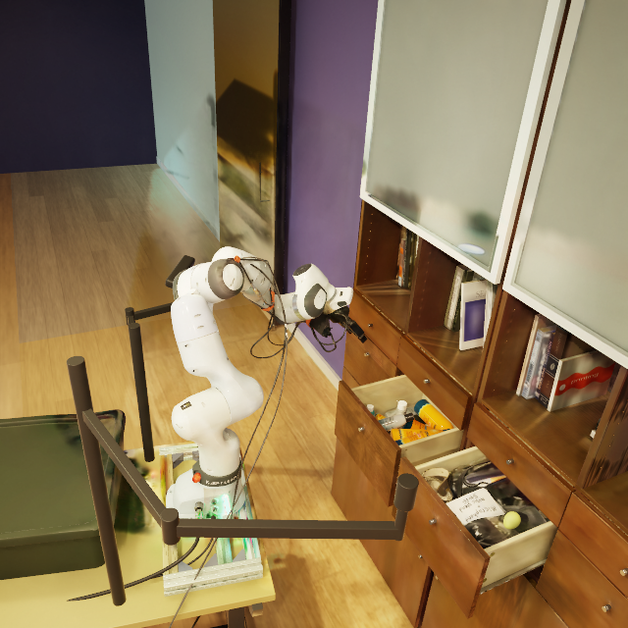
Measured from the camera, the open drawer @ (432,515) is 1.48 m away.
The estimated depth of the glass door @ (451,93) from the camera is 1.48 m.
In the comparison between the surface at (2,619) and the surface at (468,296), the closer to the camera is the surface at (2,619).
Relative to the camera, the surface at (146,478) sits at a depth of 1.78 m.
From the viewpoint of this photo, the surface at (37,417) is 1.73 m away.
